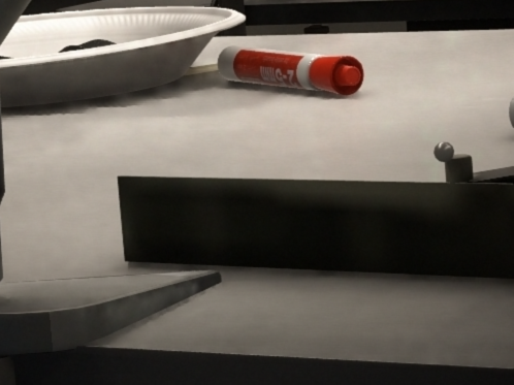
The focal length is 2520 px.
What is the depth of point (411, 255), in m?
0.741
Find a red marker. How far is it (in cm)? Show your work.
Location: (261, 61)
Edge pixels: (269, 84), (273, 49)
Span in pixels = √((273 − 269)² + (84 − 49)²) = 35 px
Physical span ≈ 1.7 cm
Depth = focal length × physical span / span in pixels = 2520 × 1.7 / 35 = 122.4 cm
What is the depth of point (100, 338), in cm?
69.4
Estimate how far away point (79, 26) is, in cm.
142.3
